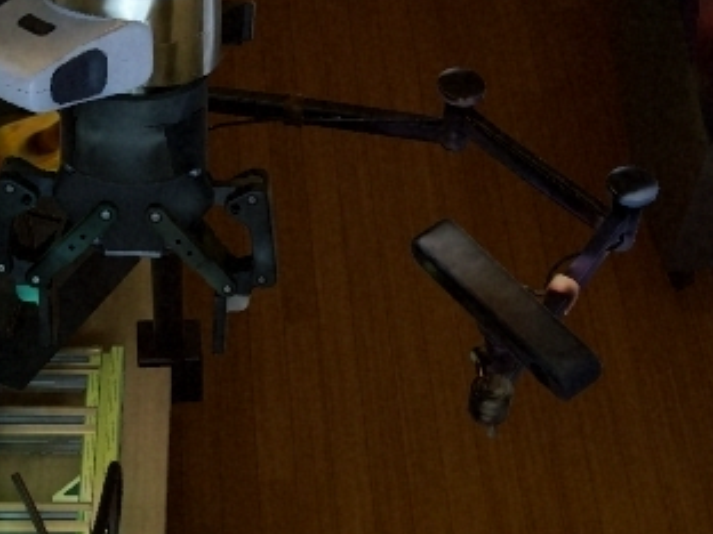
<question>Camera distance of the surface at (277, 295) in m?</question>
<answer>2.92 m</answer>
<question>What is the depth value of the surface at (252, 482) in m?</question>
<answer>2.67 m</answer>
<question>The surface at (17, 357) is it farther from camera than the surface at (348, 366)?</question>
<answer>no</answer>
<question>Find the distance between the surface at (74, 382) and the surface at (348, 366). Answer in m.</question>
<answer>1.00 m</answer>
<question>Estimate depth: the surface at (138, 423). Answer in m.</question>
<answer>1.85 m</answer>
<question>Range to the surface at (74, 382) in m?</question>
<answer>1.88 m</answer>
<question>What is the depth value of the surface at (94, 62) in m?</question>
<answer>0.82 m</answer>
